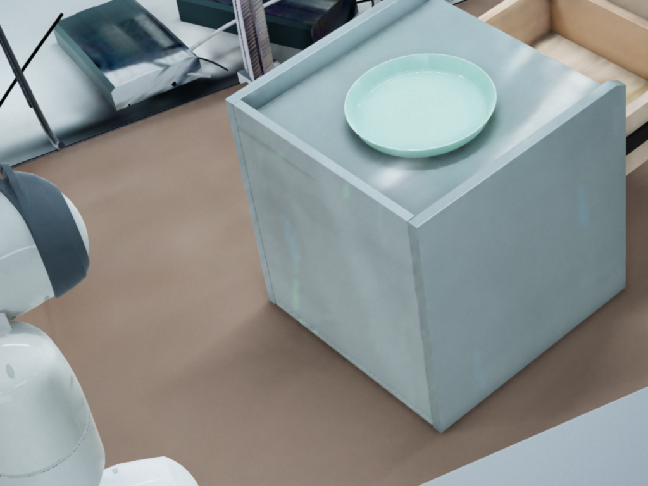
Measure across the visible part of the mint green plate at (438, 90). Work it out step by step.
Physical span ~ 18.4 cm
Edge pixels: (344, 105), (495, 105)
Span in the image = 495 - 344 = 151 px
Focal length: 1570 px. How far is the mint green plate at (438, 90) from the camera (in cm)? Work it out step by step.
Distance = focal length * physical span / span in the image = 1570 * 18.4 / 151 = 191.3 cm
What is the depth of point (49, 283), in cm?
131.7
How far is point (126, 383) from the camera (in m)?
2.11
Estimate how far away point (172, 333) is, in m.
2.17
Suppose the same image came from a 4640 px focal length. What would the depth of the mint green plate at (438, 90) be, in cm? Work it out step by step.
Distance = focal length * physical span / span in the image = 4640 * 18.4 / 151 = 565.4 cm
